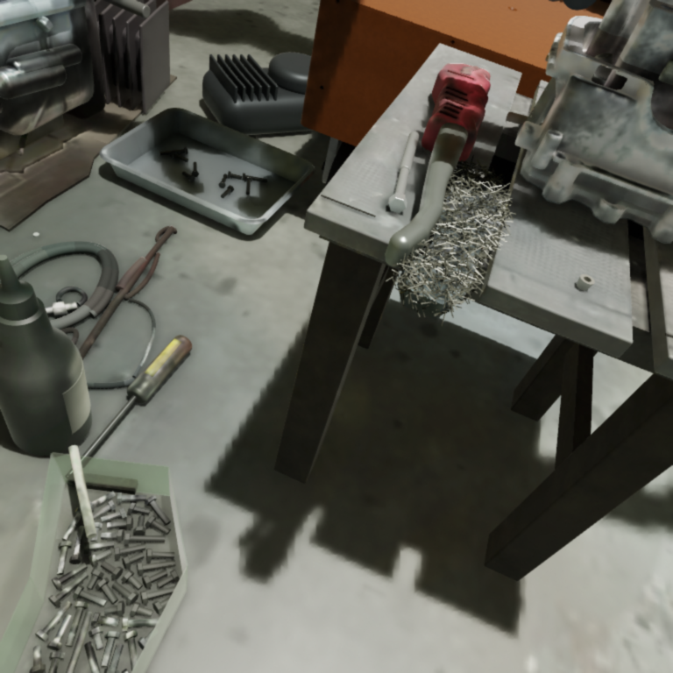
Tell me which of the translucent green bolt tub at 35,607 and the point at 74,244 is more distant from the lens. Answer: The point at 74,244.
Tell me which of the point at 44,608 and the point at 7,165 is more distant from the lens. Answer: The point at 7,165.
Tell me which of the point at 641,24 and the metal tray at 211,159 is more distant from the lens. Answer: The metal tray at 211,159.
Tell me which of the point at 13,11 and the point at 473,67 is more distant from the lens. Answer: The point at 13,11.
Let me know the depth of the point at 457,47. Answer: 0.575 m.
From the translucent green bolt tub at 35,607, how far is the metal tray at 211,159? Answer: 0.679 m.
